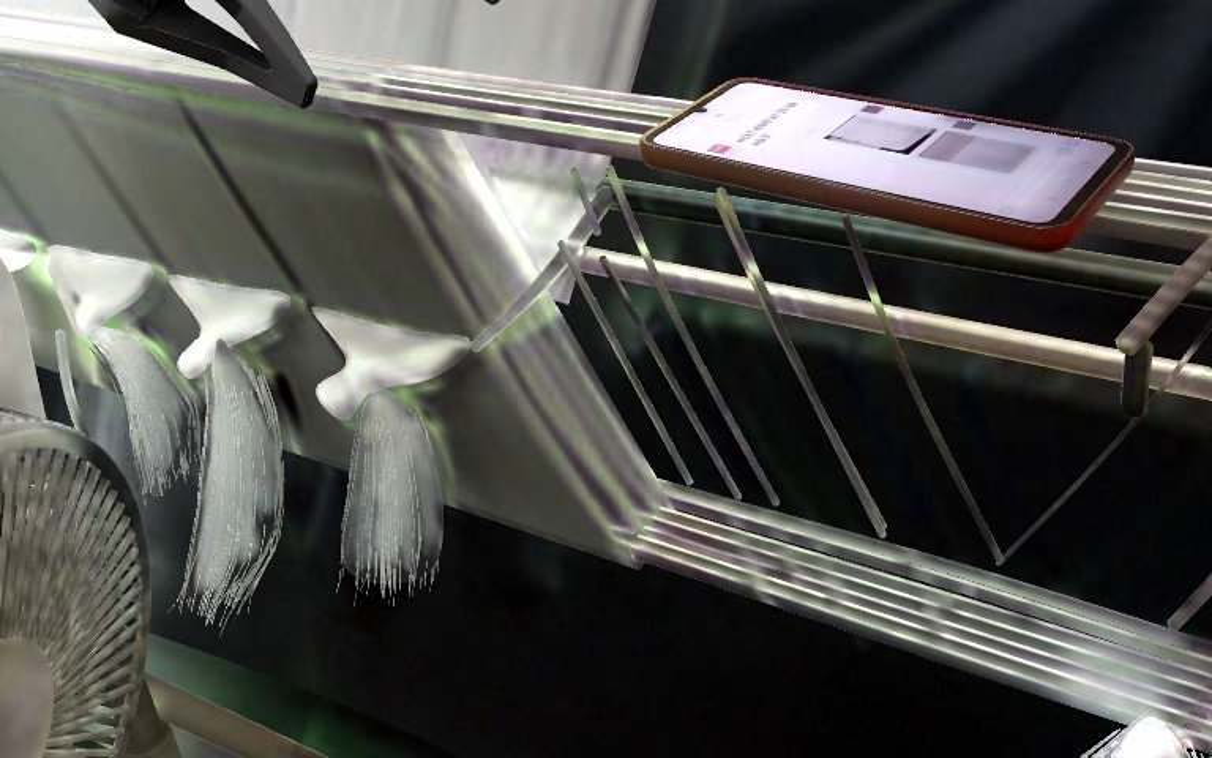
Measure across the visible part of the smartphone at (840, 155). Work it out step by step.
Real size ~ 16.9 cm
Edge pixels: (656, 125), (1107, 200)
Size in the image = sqrt((1107 - 656)**2 + (200 - 125)**2) = 457 px
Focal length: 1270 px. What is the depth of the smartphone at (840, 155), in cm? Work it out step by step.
Depth = focal length * real size / size in the image = 1270 * 16.9 / 457 = 47.0 cm
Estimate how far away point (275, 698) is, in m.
1.547
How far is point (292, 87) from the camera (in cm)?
40.8
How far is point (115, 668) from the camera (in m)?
0.772
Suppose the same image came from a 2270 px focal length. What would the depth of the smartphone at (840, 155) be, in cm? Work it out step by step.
Depth = focal length * real size / size in the image = 2270 * 16.9 / 457 = 83.9 cm
